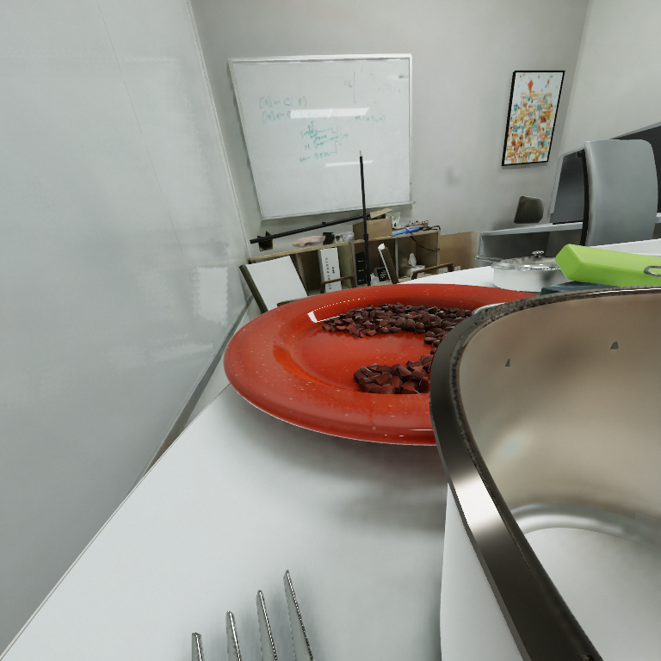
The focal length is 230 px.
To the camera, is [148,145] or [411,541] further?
[148,145]

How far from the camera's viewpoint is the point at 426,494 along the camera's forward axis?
3.10 inches

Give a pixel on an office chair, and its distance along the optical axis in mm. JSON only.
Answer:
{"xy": [612, 215], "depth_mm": 1076}

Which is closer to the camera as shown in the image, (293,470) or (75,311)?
(293,470)

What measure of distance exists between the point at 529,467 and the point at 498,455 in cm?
1.5

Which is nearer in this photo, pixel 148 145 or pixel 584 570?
pixel 584 570

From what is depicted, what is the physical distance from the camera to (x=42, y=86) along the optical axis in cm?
24.9

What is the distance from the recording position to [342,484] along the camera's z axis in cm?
8.5

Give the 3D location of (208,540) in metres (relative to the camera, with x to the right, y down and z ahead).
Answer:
(-0.040, 0.069, 0.074)

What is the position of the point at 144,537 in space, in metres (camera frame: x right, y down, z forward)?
(-0.064, 0.071, 0.077)

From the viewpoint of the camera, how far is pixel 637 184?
1071mm

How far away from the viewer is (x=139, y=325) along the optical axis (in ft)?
1.089

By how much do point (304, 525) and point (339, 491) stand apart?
1.6cm

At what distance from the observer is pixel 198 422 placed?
12.9 cm

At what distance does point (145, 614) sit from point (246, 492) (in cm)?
3.4

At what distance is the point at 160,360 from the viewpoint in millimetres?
365

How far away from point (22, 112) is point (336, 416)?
416 millimetres

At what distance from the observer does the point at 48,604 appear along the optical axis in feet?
0.210
